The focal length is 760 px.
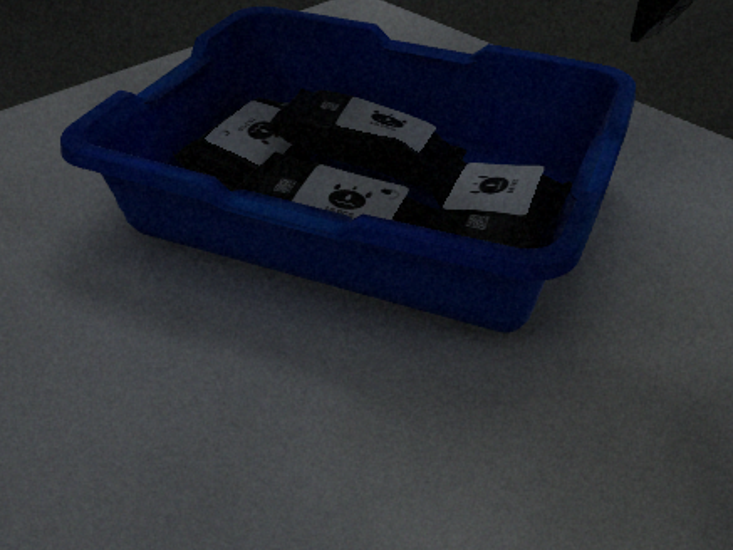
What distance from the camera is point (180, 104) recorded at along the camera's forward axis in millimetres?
549

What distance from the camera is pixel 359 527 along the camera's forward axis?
0.35 meters

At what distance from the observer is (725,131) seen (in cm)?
204.6

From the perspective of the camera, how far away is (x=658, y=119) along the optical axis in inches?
24.52

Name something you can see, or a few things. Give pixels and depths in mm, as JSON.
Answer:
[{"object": "black package", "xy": [351, 134], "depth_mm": 518}]

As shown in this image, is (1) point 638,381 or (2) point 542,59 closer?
(1) point 638,381

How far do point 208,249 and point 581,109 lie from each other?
282mm

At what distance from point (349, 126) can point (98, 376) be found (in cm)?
22.8

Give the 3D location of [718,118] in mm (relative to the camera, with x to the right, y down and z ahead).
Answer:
(1014, -452, 2102)

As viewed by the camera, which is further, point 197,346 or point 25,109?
point 25,109

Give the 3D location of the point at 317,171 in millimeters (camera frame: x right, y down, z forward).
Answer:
(-31, -68, 499)

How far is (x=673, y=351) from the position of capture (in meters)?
0.43

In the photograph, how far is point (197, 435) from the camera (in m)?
0.39

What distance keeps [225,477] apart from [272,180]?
0.20 metres

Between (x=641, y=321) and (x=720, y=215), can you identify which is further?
(x=720, y=215)

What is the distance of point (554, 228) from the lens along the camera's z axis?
1.669ft

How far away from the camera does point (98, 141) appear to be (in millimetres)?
485

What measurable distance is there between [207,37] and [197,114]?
0.195 ft
